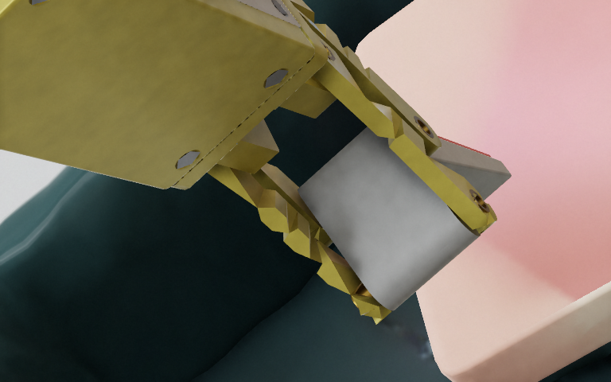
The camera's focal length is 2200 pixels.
> Find the depth of the surface at (138, 286). I need it in millimeters.
1141 mm.
> Is distance camera to the surface at (177, 321) smaller than 600 mm? (Y/N)
N.
> Say the depth of the surface at (536, 192). I need it in millimeters.
953 mm.
> Less than 900 mm from the camera: is that where the surface at (100, 146) is? (Y/N)
Y.
> Tell me the distance between the camera and the surface at (293, 87). I need it in millimeters.
411 mm.
